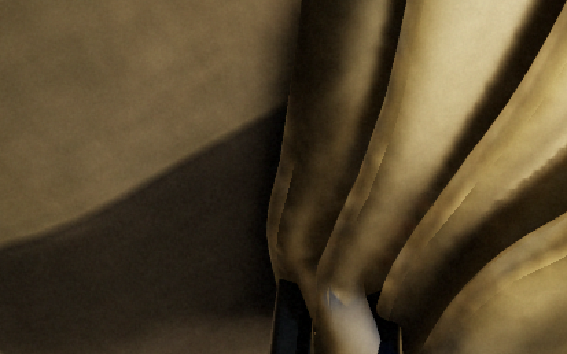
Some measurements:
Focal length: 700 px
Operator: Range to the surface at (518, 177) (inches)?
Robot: 3.3 in
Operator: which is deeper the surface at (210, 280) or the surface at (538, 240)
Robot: The surface at (210, 280)
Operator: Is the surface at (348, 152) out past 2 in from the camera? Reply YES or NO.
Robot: YES
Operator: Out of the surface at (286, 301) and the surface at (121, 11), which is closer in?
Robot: The surface at (121, 11)
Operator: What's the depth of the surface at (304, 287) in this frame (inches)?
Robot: 4.6 in
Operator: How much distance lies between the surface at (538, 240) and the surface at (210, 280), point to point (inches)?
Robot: 2.4 in
